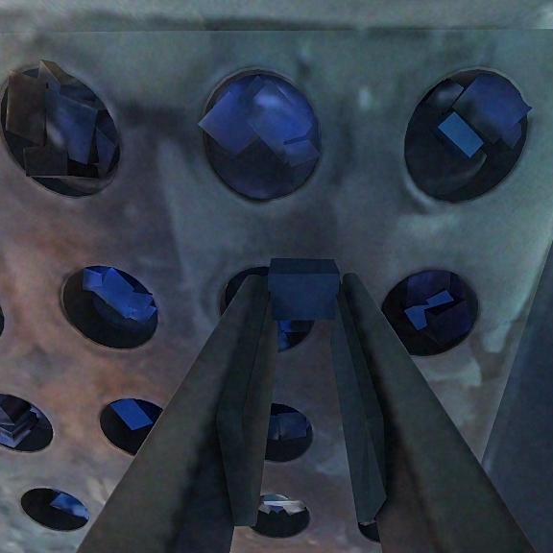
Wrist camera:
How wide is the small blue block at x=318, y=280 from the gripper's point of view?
Around 1.6 cm
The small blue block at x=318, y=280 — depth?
Around 6.4 cm
